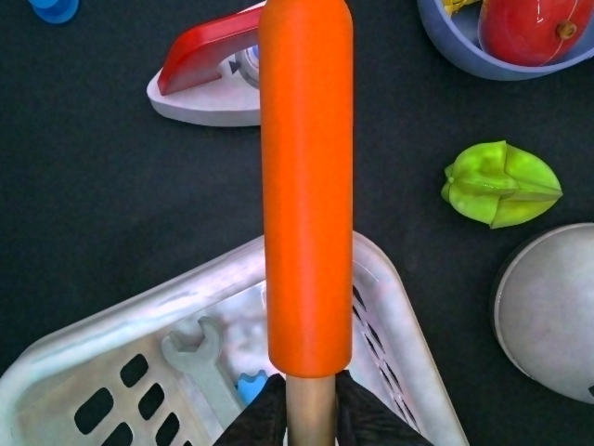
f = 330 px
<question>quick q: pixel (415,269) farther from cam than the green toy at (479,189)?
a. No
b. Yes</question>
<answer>b. Yes</answer>
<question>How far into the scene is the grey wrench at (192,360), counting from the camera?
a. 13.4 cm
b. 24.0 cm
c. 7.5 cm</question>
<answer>b. 24.0 cm</answer>
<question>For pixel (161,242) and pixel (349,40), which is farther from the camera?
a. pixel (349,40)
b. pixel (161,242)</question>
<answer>b. pixel (161,242)</answer>
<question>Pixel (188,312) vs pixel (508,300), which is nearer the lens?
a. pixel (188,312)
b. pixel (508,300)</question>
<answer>a. pixel (188,312)</answer>
